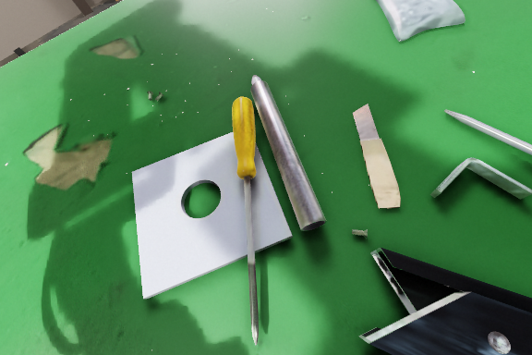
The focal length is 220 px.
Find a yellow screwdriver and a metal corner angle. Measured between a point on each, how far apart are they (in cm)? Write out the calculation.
Yellow screwdriver: pixel (241, 145), depth: about 18.5 cm
Metal corner angle: pixel (504, 179), depth: about 15.6 cm
Offset in the image plane: about 19.2 cm
Depth offset = 18.5 - 15.6 = 2.9 cm
Distance = sqrt(offset in the image plane^2 + depth offset^2) = sqrt(19.2^2 + 2.9^2) = 19.4 cm
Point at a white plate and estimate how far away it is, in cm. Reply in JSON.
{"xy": [167, 242], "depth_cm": 17.5}
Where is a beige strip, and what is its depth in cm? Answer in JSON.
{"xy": [378, 177], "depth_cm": 17.8}
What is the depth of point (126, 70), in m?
0.304
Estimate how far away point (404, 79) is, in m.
0.223
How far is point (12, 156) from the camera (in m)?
0.260
